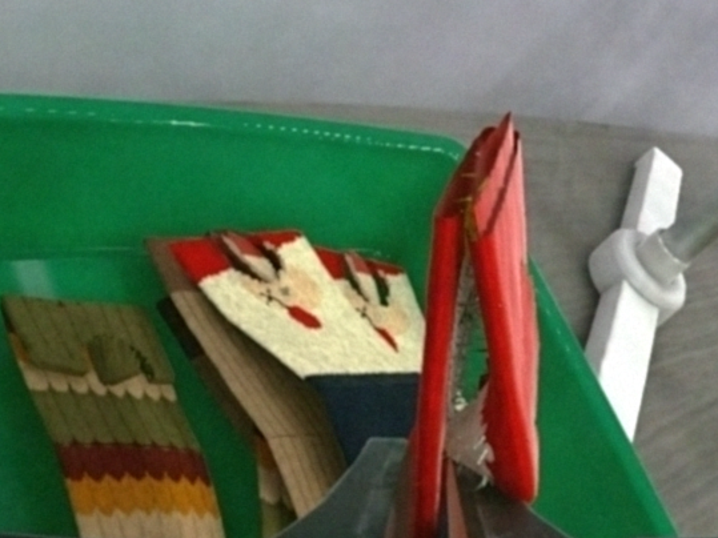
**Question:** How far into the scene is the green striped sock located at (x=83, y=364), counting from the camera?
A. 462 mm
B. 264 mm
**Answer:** B.

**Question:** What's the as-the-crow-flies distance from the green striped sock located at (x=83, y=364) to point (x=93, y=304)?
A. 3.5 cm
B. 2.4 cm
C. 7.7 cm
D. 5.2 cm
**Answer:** A.

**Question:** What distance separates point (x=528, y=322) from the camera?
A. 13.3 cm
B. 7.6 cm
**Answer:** A.

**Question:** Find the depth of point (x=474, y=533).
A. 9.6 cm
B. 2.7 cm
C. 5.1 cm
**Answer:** A.

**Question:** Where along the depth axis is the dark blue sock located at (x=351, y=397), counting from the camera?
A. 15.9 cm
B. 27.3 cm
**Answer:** B.

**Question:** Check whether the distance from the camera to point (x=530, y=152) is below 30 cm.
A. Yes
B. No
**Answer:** B.

